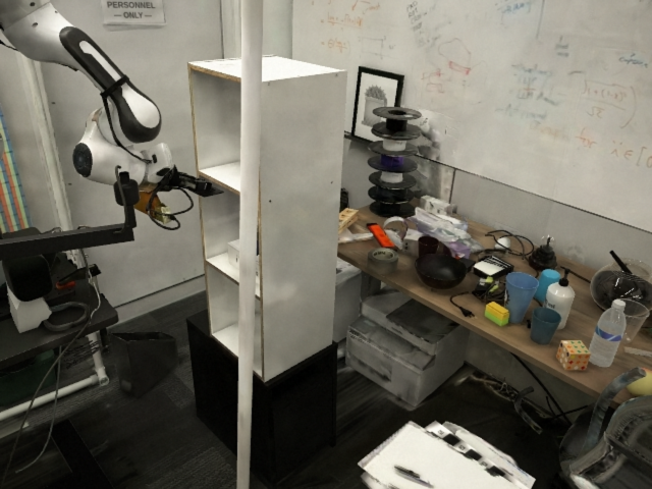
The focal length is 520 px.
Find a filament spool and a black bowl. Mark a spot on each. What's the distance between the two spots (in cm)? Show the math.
Filament spool: pixel (398, 143), depth ~ 209.0 cm
Black bowl: pixel (437, 274), depth ~ 179.4 cm
Offset across the image ~ 51.7 cm
Depth offset = 209.0 - 179.4 = 29.6 cm
Total distance = sqrt(offset across the image**2 + depth offset**2) = sqrt(51.7**2 + 29.6**2) = 59.6 cm
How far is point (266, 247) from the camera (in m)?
1.414
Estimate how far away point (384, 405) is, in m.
2.220
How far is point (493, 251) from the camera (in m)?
1.926
